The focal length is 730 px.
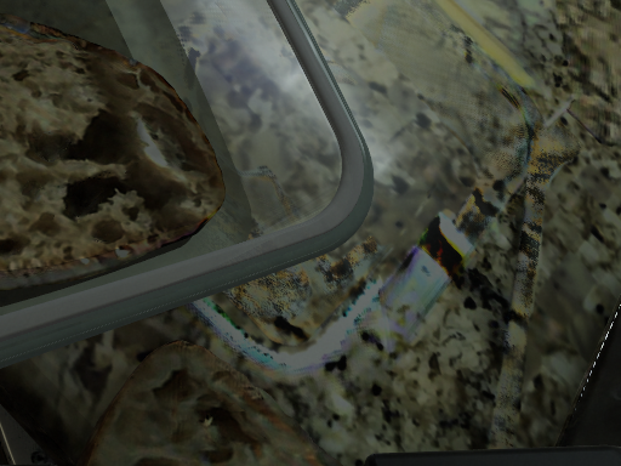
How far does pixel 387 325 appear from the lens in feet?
0.834

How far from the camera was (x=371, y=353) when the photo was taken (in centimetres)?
24.7

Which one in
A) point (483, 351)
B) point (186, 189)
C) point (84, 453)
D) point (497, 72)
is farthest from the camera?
point (497, 72)

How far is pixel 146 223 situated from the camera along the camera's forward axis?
8.43 inches

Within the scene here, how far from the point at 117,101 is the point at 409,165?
4.62 inches

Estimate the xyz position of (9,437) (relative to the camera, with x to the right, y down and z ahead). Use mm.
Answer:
(-117, 80, 285)

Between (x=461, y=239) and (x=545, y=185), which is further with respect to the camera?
(x=545, y=185)

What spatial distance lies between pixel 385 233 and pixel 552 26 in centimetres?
16.5

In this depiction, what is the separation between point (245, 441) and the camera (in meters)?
0.213

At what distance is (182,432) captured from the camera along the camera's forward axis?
8.09 inches

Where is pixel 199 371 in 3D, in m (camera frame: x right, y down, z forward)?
(-0.032, 0.040, 0.212)

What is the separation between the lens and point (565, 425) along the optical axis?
245 mm

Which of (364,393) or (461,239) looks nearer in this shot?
(364,393)

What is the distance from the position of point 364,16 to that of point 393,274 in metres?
0.117

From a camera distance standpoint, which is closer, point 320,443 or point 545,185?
point 320,443

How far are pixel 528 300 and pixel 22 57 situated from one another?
0.653 feet

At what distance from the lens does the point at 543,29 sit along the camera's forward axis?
0.357 metres

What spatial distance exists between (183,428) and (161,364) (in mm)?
19

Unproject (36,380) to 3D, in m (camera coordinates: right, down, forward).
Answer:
(-0.076, 0.041, 0.203)

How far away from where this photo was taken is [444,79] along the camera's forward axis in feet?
1.033

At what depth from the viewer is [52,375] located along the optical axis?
204mm

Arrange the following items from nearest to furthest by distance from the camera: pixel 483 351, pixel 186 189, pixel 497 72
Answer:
1. pixel 186 189
2. pixel 483 351
3. pixel 497 72
